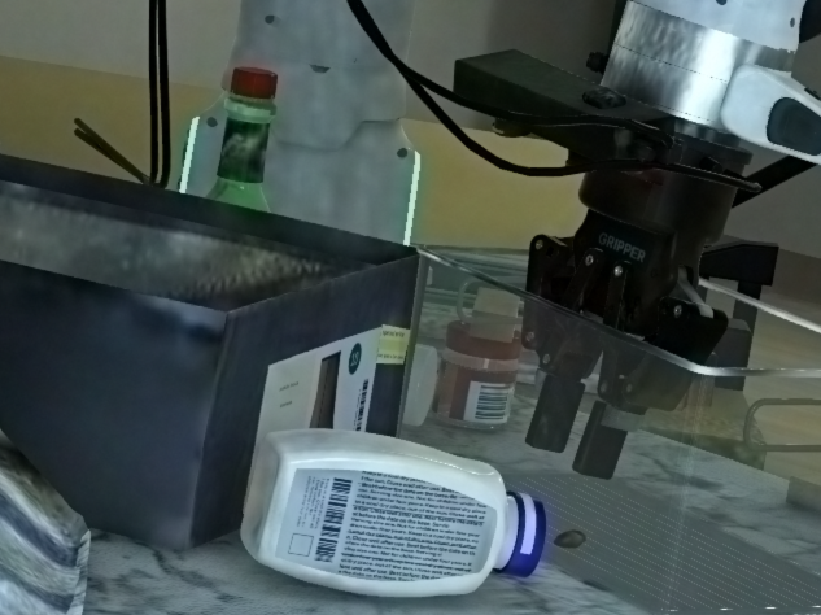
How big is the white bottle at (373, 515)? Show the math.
True size ≈ 12.7 cm
Opposite edges: (250, 486), (513, 548)
Apparent size = √((513 − 250)² + (548 − 486)²) = 270 px
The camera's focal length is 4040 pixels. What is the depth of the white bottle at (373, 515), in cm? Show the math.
Distance = focal length × true size / apparent size = 4040 × 12.7 / 270 = 190.0 cm
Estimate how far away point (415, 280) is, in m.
2.116
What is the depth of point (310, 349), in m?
1.994
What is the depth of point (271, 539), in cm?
185.5
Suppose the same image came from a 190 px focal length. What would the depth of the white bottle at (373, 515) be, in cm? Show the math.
Distance = focal length × true size / apparent size = 190 × 12.7 / 270 = 8.9 cm
